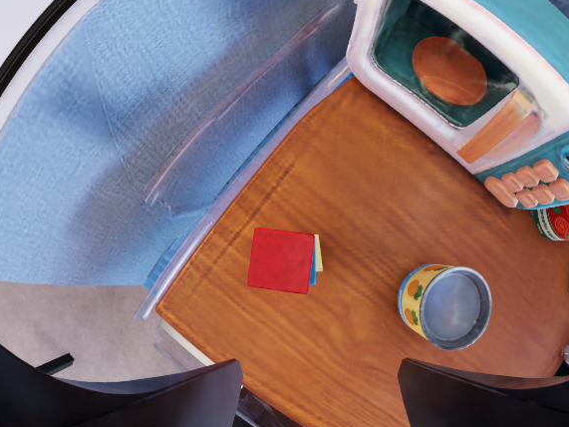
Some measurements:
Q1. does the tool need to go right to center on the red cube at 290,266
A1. nope

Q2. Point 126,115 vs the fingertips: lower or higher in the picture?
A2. In the picture, point 126,115 appears higher than the fingertips.

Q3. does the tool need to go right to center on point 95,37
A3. nope

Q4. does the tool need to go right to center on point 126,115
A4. nope

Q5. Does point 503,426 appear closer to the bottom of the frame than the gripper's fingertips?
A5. Yep.

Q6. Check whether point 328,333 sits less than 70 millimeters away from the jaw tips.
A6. nope

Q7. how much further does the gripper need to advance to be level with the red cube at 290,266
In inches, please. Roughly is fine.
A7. 2 inches ahead.

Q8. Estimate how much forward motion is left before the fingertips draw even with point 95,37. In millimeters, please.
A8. 160 millimeters from the fingertips.

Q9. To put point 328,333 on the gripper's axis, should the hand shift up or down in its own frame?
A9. It's down.

